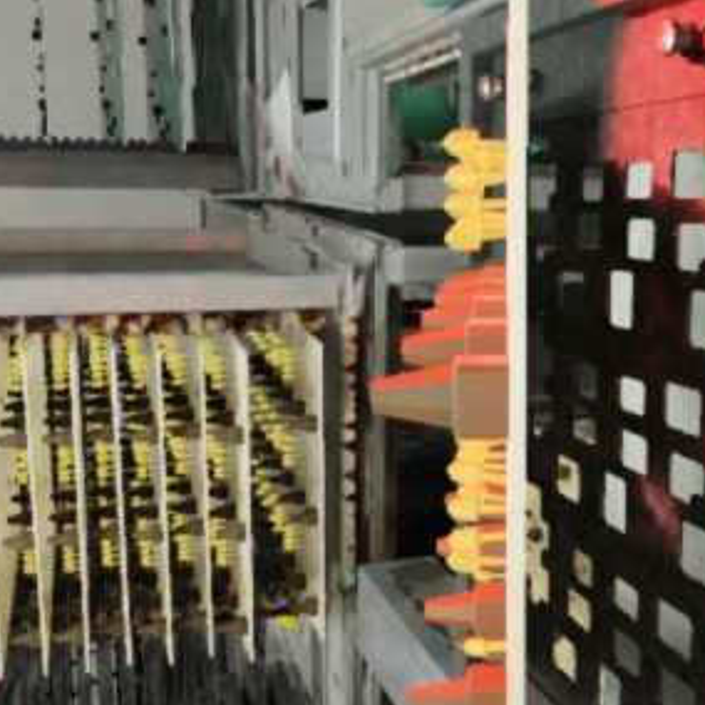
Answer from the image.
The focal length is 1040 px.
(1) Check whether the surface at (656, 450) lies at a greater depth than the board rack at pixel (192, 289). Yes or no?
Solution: no
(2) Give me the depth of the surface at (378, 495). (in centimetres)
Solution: about 60.8 centimetres
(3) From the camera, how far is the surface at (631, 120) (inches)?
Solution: about 9.6 inches
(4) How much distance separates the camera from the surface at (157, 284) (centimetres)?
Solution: about 56.8 centimetres
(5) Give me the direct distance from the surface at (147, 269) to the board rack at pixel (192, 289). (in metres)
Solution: about 0.214 metres
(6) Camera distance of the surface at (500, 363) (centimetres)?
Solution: about 10.8 centimetres
